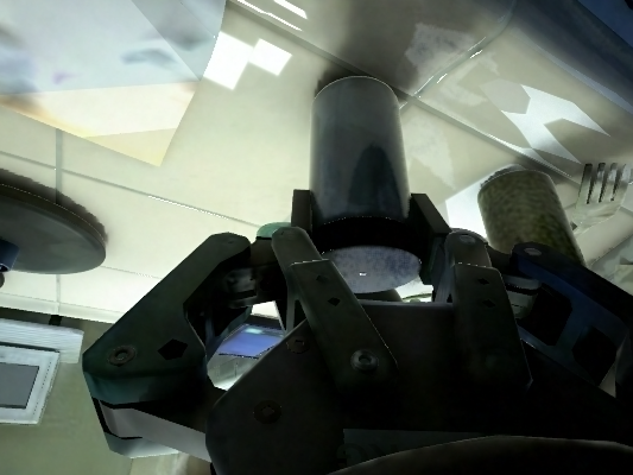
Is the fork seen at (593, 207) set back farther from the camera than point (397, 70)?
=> yes
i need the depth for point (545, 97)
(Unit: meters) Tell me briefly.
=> From where the picture was taken, point (545, 97) is about 0.184 m away.
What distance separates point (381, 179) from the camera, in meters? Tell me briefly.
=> Point (381, 179) sits 0.145 m from the camera.
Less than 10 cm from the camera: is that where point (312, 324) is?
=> yes
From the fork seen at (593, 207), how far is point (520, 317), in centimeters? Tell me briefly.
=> From the fork seen at (593, 207) to point (520, 317) it is 16.8 cm.
